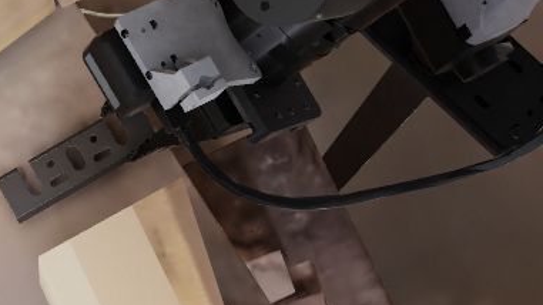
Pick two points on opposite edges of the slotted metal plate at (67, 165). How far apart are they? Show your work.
True span ≈ 9.3 cm
Endpoints: (7, 201), (147, 120)
Span in the image = √((147 − 7)² + (201 − 120)²) = 162 px
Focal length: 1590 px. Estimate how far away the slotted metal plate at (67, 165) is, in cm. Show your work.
Distance = focal length × true span / span in the image = 1590 × 9.3 / 162 = 91.3 cm
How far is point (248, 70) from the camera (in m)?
0.811
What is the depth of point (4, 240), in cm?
91.2
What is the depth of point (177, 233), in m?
0.707
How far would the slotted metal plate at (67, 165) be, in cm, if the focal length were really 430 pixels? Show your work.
Distance = focal length × true span / span in the image = 430 × 9.3 / 162 = 24.7 cm
